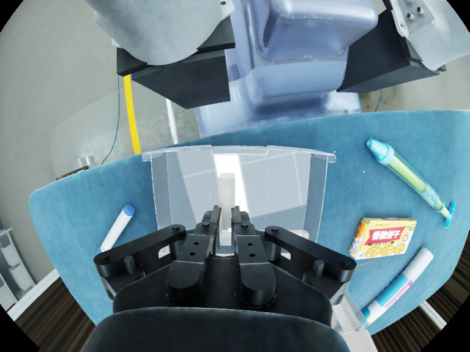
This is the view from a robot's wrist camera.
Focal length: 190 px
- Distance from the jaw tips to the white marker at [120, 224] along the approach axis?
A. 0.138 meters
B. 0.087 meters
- B.
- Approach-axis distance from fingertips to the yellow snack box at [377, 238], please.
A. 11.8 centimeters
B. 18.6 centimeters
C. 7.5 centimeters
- C.
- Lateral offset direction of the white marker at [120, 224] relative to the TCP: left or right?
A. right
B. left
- B.
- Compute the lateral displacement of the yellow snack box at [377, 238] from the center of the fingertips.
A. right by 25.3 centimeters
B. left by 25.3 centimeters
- A.
